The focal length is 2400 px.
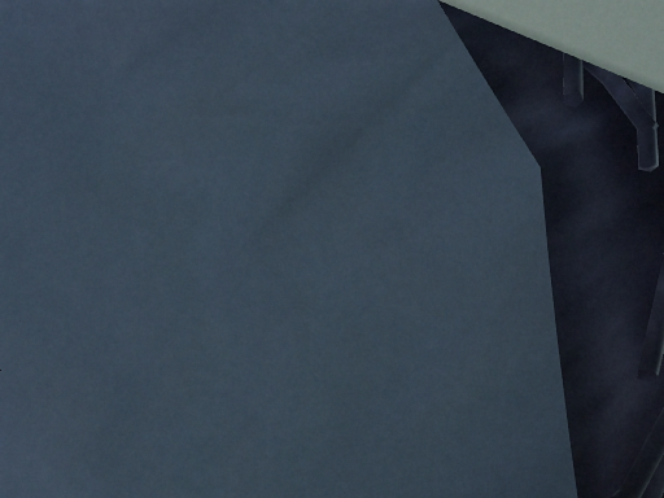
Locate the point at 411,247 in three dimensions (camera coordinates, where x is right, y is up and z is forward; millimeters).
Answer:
(13, 0, 392)

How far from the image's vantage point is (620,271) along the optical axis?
0.380 m

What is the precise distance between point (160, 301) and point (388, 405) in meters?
0.062

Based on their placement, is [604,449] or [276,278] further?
[276,278]

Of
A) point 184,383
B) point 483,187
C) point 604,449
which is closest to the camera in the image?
point 604,449

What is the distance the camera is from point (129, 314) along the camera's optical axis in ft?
1.425

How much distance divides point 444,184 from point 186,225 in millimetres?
55

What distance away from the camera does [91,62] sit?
17.42 inches

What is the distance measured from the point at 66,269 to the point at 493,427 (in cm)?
10.9

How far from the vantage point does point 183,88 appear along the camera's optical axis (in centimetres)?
43.2

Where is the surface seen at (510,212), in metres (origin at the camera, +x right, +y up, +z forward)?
(0.029, 0.006, 0.386)

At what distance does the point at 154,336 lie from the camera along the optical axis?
428 mm

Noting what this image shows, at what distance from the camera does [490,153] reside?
0.393 meters

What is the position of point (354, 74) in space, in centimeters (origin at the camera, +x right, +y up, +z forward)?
(0.4, 3.0, 41.3)

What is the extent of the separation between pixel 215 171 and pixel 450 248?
5.5 centimetres

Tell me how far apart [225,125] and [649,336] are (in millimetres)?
93

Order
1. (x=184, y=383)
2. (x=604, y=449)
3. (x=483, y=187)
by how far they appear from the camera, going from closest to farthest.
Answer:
(x=604, y=449)
(x=483, y=187)
(x=184, y=383)

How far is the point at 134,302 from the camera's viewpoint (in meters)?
0.433

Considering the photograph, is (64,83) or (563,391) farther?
(64,83)

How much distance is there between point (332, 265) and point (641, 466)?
0.068 metres

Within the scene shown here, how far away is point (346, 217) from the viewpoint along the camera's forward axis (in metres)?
0.402

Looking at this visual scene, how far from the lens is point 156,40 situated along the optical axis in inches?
17.27

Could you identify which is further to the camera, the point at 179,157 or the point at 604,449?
the point at 179,157
